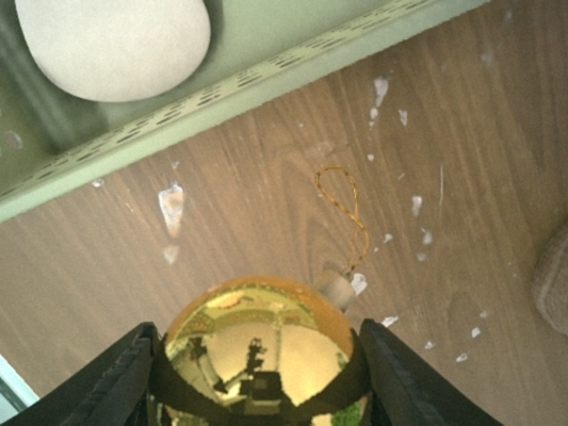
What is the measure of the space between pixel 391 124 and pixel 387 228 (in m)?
0.060

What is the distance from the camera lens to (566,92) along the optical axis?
0.216m

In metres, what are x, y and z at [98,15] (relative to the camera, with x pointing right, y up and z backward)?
(-0.075, 0.079, -0.160)

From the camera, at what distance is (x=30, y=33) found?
160 millimetres

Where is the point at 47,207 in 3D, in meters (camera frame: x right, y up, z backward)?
(-0.124, 0.003, -0.209)

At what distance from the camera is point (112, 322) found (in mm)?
237

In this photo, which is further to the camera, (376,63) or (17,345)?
(17,345)

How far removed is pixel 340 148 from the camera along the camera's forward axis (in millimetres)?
214

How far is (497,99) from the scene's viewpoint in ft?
0.700

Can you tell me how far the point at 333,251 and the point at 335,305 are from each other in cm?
14.6

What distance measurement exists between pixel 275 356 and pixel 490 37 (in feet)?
0.668

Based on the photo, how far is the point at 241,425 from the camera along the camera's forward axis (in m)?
0.065

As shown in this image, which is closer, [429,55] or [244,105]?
[244,105]

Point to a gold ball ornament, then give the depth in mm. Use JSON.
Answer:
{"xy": [282, 365], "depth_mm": 68}

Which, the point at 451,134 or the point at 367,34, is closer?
the point at 367,34

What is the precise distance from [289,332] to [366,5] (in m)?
0.169

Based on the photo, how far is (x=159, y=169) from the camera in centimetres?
20.8

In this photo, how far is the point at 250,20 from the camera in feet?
0.607
